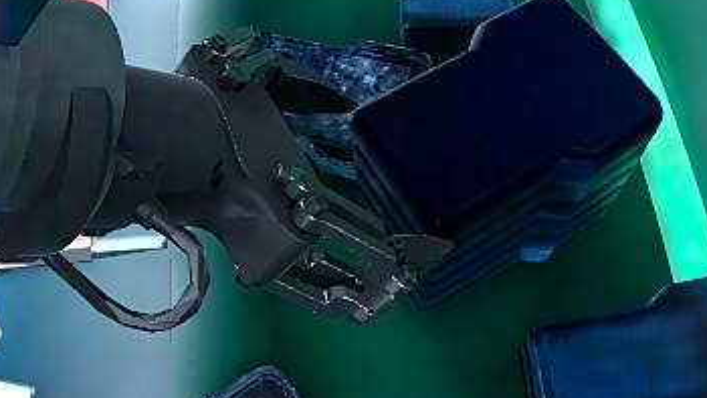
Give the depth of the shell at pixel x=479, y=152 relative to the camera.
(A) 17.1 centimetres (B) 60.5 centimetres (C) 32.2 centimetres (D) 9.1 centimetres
C
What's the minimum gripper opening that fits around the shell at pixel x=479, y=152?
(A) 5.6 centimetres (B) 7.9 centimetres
B
